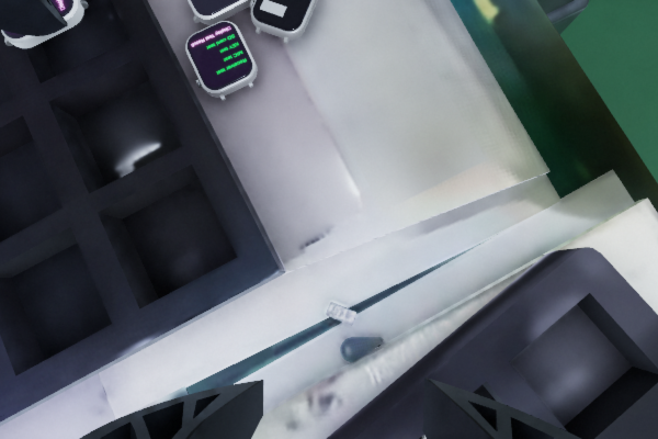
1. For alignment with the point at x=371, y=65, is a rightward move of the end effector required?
Yes.
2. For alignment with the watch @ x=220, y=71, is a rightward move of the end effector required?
No.
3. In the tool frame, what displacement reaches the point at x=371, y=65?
Right: 2.1 cm, then up: 14.5 cm, then forward: 15.3 cm.
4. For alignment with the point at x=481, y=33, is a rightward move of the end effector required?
Yes.
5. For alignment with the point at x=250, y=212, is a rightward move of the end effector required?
No.
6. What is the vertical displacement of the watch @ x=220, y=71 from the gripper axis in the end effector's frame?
Up: 13.8 cm.
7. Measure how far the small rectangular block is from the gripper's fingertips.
13.6 cm.
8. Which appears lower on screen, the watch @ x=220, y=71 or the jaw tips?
The jaw tips.
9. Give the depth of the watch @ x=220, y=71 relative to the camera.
24.8 cm.
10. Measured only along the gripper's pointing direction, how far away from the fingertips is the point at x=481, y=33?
17.4 cm.
